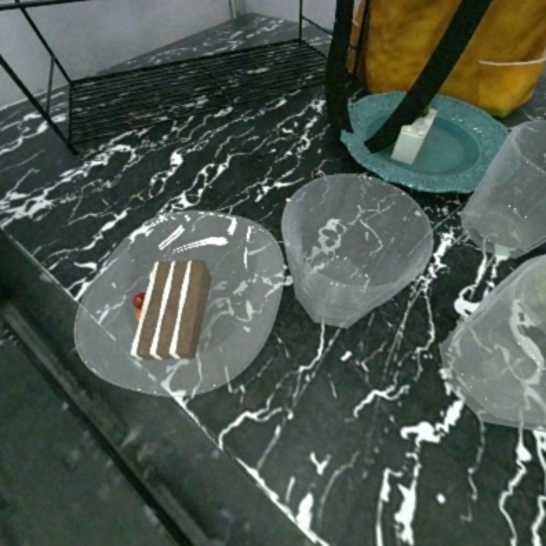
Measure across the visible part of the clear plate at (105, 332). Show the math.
Physical span ≈ 15.0 cm
Edge pixels: (156, 395), (202, 211)
Span in pixels = √((202 - 156)² + (395 - 211)²) = 190 px
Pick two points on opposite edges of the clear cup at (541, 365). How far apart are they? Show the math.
Physical span ≈ 8.2 cm
Edge pixels: (541, 255), (541, 431)
Span in pixels = 431 - 255 = 176 px
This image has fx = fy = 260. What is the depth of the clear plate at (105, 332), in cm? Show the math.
Depth = focal length × physical span / span in pixels = 260 × 15.0 / 190 = 20.5 cm
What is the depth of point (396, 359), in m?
0.187
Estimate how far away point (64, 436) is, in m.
0.160
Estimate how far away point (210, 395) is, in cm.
17.5
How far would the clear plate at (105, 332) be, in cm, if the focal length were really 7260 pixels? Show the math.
Depth = focal length × physical span / span in pixels = 7260 × 15.0 / 190 = 573.2 cm
